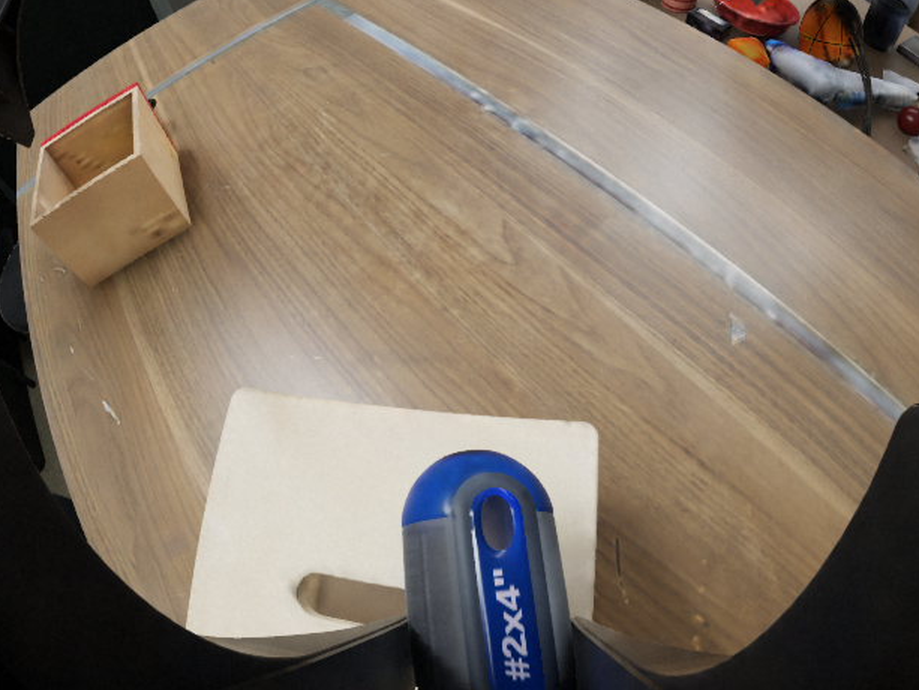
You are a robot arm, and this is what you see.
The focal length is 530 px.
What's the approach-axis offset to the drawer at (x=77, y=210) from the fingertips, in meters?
0.217 m forward.
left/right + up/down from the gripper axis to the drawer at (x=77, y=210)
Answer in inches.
It's 12.9 in to the left and 3.4 in up.
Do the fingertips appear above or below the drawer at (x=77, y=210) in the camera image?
The fingertips appear below the drawer at (x=77, y=210) in the camera image.
